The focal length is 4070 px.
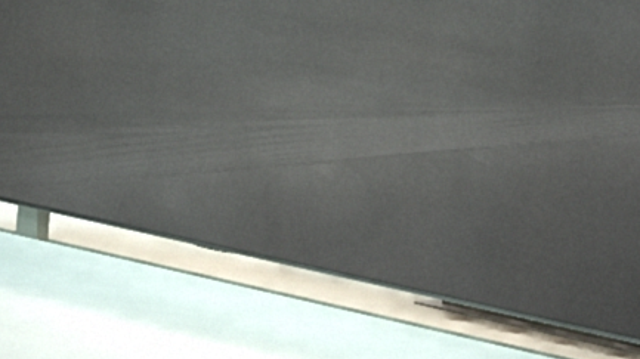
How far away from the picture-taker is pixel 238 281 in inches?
124.04

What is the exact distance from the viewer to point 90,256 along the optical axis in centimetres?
321.0

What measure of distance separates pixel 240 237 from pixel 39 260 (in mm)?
164

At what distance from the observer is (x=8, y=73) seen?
3280 mm

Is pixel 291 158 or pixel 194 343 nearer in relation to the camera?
pixel 194 343

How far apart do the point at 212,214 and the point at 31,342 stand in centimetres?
36.0

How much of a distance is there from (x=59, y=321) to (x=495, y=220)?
32.6 centimetres

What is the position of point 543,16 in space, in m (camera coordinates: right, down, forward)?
(0.160, -0.117, 2.920)

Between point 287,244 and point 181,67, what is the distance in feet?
0.565

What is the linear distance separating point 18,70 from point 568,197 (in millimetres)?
562

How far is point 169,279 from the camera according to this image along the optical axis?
3128mm

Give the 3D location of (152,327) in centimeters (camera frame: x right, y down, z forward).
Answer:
(-11.9, 10.6, 291.2)

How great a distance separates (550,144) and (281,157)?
0.259 metres

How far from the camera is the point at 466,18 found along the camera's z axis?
2.966 meters

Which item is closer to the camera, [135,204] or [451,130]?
[451,130]

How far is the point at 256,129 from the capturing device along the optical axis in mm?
3106

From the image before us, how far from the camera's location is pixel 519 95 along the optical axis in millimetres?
2937

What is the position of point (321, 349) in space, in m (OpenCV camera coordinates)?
(0.001, 0.120, 2.882)

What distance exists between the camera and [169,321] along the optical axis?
294.2cm

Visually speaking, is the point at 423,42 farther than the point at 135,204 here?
No

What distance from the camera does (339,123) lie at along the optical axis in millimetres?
3051
